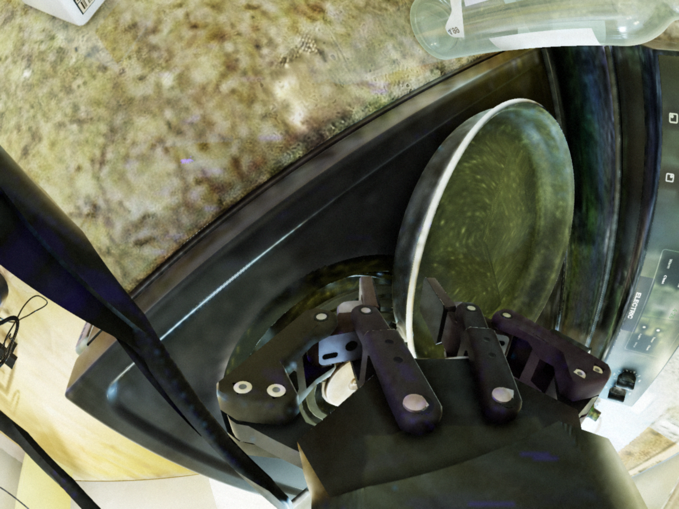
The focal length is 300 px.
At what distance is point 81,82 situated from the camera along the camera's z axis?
0.125 meters

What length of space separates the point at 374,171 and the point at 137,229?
0.172 m

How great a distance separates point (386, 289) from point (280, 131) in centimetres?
14.4

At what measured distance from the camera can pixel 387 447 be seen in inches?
2.36

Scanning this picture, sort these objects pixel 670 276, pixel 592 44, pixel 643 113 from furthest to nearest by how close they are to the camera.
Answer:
pixel 670 276 > pixel 643 113 > pixel 592 44

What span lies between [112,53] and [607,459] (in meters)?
0.284

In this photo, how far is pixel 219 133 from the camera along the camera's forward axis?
0.188 m

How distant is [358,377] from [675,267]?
46.6 cm

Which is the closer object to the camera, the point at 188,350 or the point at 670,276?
the point at 188,350

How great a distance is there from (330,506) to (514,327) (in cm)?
9.8

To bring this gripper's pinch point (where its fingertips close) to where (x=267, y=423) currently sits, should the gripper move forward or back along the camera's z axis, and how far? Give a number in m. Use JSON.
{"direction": "back", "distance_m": 0.095}

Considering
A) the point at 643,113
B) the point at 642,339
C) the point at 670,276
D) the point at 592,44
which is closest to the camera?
the point at 592,44

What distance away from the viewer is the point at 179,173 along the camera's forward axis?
0.603 feet

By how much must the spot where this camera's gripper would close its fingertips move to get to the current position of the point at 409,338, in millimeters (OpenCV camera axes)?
(13, 34, 23)

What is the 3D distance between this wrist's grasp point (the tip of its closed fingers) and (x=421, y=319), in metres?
0.103

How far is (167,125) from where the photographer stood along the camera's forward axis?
0.553 feet

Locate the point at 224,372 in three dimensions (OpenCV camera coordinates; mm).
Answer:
(-82, 84, 193)

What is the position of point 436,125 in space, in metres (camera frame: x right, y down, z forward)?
(0.073, -0.097, 0.205)

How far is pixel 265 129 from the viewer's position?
0.203 meters

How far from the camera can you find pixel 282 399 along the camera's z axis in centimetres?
7.2

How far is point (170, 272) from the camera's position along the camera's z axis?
18.2cm

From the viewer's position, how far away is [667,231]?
0.216 metres

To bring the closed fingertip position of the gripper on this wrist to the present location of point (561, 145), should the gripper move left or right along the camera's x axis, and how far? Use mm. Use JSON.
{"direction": "right", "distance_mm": 192}

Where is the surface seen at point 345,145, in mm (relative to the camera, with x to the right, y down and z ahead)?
(4, -77, 204)

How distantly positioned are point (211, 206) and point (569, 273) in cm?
57.0

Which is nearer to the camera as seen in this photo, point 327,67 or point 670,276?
point 327,67

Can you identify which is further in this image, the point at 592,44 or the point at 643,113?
the point at 643,113
